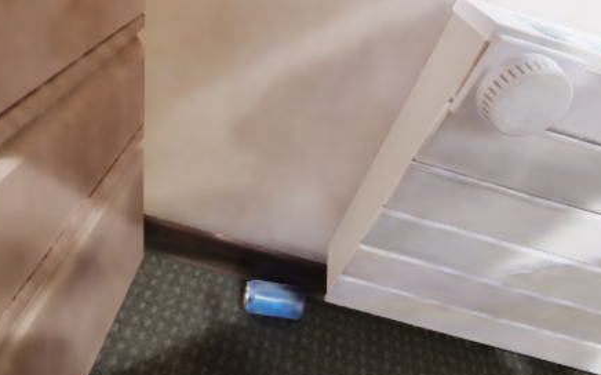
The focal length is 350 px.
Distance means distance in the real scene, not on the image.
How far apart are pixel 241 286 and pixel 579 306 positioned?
569mm

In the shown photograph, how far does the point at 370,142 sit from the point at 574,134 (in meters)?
0.233

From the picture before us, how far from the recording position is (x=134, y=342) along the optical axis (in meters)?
0.591

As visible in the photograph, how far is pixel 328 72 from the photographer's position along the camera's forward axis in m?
0.476

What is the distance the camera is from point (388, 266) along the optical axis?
515 mm

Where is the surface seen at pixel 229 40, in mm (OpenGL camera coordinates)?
(-95, 192, -457)

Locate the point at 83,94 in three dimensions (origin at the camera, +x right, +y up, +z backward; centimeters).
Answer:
(-18.1, 7.7, -27.8)

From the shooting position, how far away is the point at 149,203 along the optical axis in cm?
65.3

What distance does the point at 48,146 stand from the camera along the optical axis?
0.784 feet

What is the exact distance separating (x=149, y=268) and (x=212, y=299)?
152mm

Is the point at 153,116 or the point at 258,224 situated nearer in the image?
the point at 153,116

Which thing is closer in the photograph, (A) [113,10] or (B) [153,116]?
(A) [113,10]

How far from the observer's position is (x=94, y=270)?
1.271ft

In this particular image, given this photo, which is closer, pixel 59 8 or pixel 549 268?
pixel 59 8

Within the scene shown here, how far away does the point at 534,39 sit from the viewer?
320mm

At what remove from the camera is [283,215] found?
0.645 meters

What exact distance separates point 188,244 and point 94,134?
443mm

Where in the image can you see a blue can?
(254, 298)
